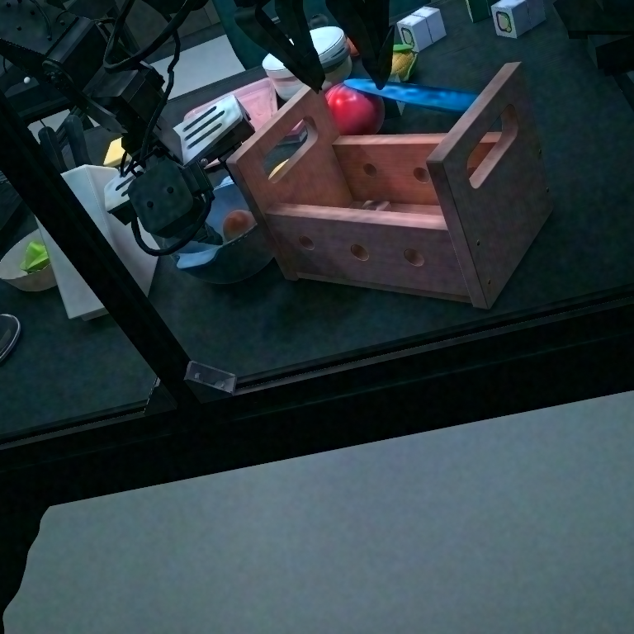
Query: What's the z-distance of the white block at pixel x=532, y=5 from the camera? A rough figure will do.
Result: 83 cm
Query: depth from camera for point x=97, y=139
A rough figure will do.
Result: 116 cm
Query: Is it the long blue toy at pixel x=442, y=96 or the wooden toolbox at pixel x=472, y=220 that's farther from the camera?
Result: the long blue toy
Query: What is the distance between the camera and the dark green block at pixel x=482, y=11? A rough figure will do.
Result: 91 cm
